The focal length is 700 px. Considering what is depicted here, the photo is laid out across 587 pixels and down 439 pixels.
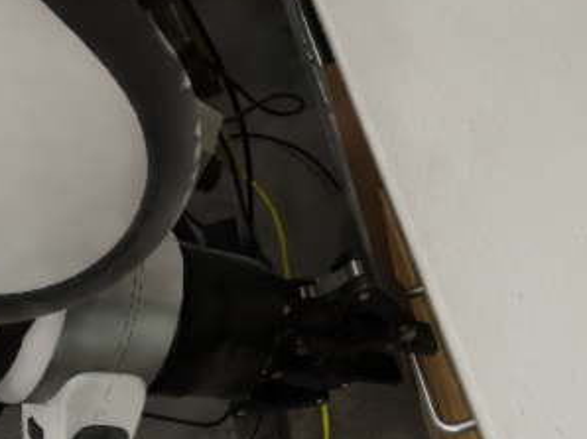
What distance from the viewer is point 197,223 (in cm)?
155.4

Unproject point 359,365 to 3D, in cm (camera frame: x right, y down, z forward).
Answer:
(4.2, 9.1, 43.1)

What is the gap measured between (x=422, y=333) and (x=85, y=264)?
0.277 m

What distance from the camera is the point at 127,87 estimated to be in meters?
0.178

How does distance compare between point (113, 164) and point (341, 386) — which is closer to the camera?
point (113, 164)

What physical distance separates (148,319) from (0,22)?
16.2cm

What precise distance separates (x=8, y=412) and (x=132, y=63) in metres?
1.351

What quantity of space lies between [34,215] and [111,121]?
2.8 centimetres

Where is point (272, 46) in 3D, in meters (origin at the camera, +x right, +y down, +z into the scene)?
(-0.045, -0.453, 1.885)

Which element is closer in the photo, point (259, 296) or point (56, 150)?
point (56, 150)

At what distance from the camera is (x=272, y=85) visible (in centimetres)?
179.0

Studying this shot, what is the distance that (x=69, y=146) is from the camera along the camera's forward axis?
17.2cm

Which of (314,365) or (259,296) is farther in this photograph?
(314,365)

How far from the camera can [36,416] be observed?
326mm

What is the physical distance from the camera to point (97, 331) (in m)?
0.291

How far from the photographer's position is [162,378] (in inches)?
12.96

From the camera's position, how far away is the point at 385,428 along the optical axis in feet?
3.901

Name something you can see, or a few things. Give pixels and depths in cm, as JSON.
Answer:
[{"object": "drawer handle", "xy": [432, 410], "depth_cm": 41.6}]
